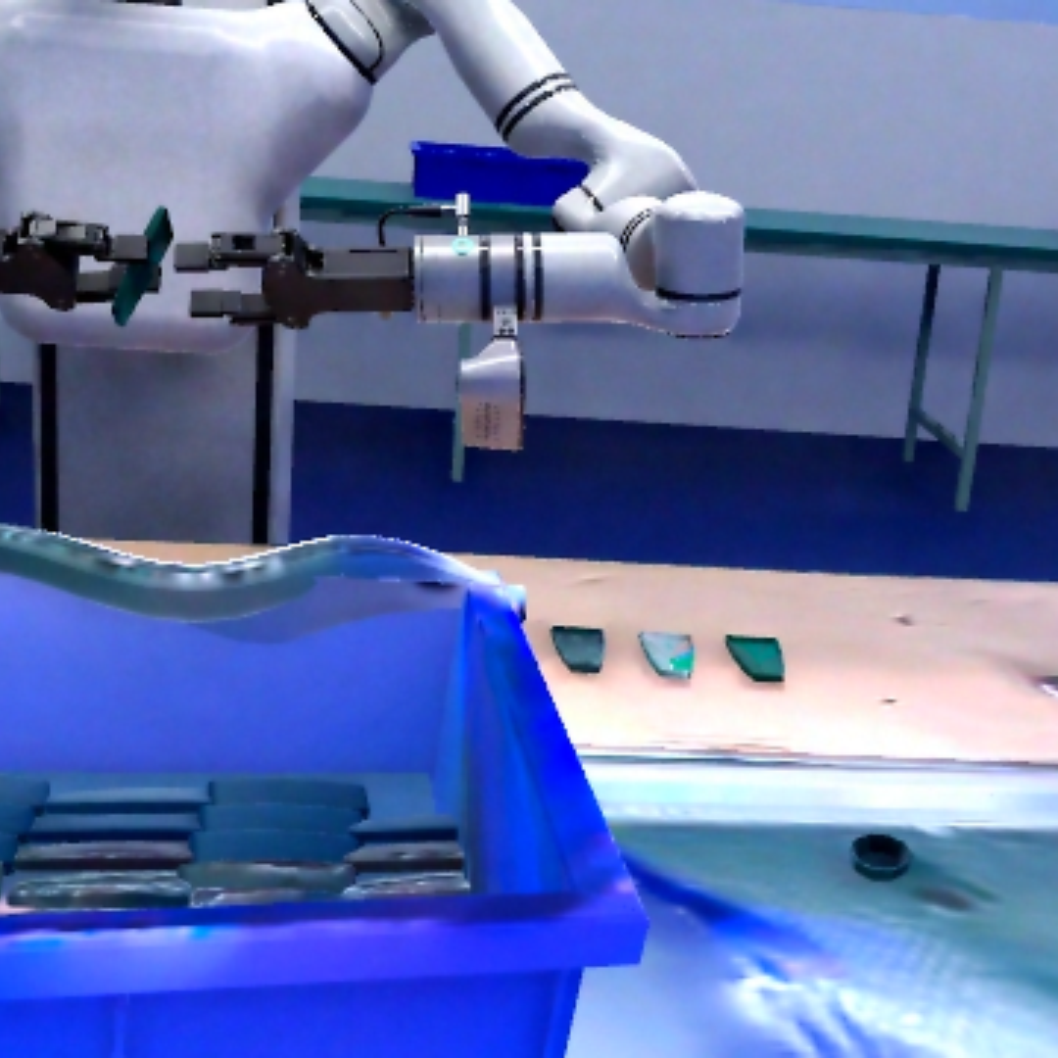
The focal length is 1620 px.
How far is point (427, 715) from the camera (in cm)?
89.3
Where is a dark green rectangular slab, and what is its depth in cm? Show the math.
Pixel: (119, 310)
Endpoints: (114, 322), (168, 214)
Span in the image = √((168 - 114)² + (322 - 214)²) = 121 px
Actual span ≈ 8.4 cm
Depth = focal length · actual span / span in the image = 1620 · 8.4 / 121 = 112.5 cm
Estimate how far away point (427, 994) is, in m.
0.530
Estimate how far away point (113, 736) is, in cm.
87.1
